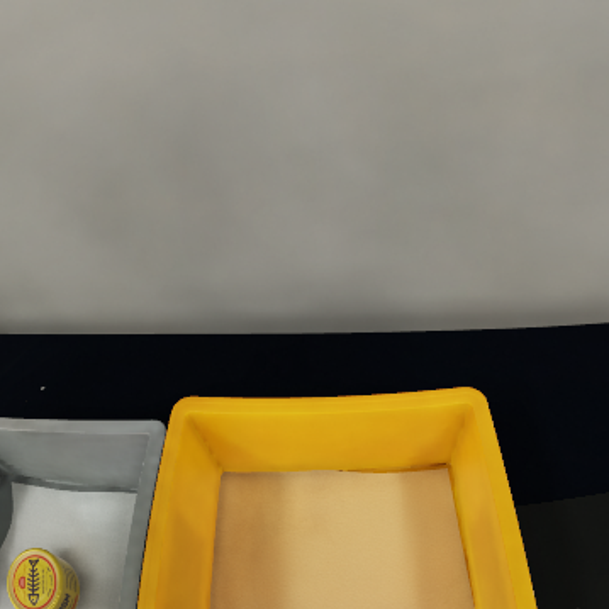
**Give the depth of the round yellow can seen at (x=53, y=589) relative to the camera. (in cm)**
The depth is 33.8 centimeters.

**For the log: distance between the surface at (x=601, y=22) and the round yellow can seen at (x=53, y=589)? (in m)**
Best guess: 0.800 meters.

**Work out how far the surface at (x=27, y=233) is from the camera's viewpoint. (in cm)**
I'd say 61.3 centimeters.

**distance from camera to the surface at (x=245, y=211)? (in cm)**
57.2 centimeters, roughly.

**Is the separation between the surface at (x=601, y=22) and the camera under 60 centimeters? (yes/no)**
Yes.

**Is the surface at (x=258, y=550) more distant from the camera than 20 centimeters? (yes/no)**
Yes.

